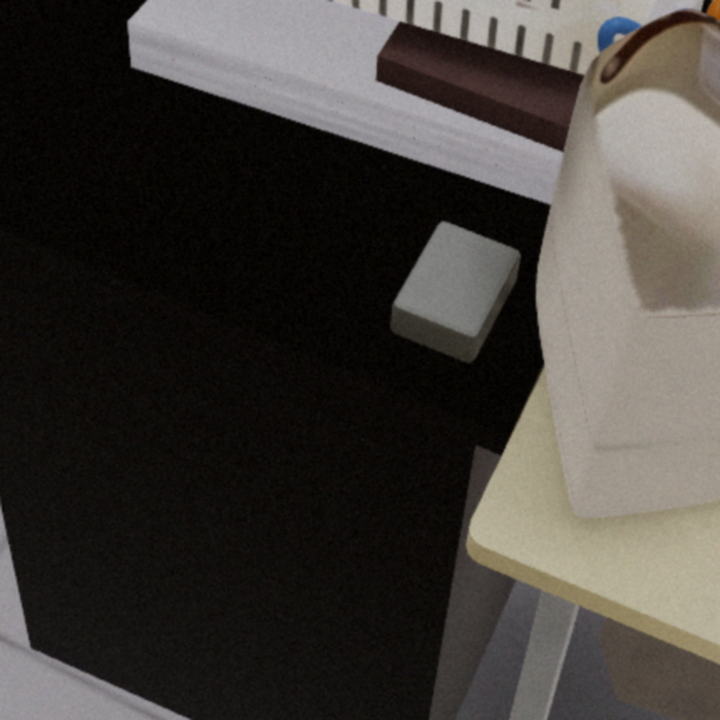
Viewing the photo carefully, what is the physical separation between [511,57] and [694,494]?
1.076 ft

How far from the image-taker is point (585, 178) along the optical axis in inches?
42.38

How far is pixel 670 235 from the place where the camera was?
40.03 inches

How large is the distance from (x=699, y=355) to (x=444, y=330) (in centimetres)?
22.8

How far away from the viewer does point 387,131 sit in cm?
130.6

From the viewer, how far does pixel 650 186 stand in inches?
40.75

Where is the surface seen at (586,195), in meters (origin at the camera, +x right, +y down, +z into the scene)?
(0.129, -0.094, 1.074)

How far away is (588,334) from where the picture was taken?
3.573 ft

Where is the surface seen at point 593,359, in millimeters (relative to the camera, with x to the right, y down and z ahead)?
(133, 0, 1081)

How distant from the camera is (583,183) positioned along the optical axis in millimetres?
1081

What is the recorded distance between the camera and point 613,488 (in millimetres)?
1139

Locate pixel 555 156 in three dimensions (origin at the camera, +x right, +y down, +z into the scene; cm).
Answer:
(13.1, -13.7, 126.6)

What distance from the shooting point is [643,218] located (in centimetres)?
102.2

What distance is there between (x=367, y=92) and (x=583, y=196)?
25.8cm

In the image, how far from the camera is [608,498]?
1.149m
